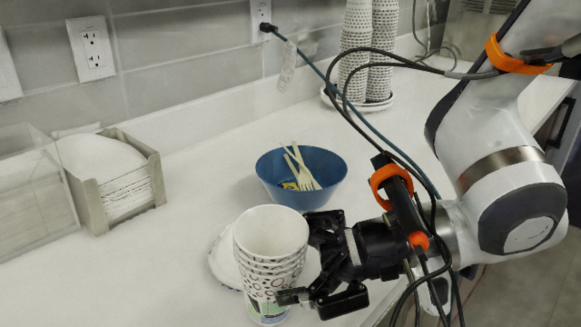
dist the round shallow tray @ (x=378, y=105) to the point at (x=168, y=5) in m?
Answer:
approx. 0.627 m
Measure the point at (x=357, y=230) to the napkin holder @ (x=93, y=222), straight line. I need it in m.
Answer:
approx. 0.434 m
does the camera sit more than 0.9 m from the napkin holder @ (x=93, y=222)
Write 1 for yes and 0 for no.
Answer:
0
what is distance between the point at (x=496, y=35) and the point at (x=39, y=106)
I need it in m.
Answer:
approx. 0.716 m
